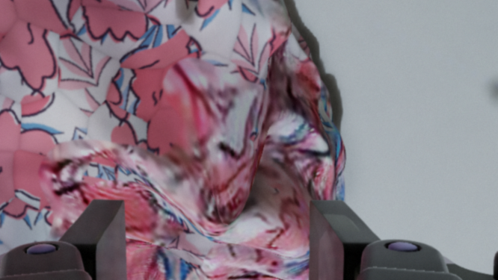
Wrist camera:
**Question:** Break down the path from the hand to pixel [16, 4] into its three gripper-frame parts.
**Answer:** left by 79mm, then up by 66mm, then forward by 106mm

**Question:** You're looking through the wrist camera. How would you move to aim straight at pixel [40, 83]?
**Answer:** left by 71mm, then up by 34mm

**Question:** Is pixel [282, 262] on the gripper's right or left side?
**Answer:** right

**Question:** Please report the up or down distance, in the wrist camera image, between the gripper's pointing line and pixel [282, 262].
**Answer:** down by 39mm

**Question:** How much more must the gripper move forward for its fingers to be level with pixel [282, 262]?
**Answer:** 103mm

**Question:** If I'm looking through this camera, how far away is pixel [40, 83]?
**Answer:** 243mm

